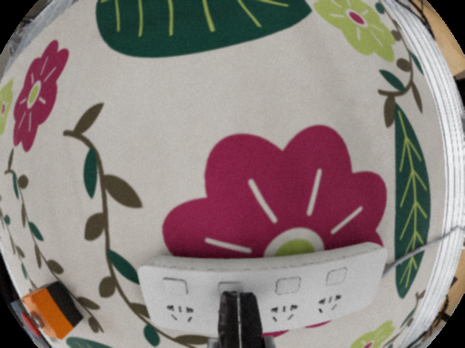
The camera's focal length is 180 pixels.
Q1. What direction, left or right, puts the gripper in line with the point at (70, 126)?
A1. left

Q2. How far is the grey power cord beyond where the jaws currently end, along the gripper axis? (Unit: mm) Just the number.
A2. 20

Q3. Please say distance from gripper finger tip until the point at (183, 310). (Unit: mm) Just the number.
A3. 49

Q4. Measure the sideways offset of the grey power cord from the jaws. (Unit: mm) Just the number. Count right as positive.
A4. 164

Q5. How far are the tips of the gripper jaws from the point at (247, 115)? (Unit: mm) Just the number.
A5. 140

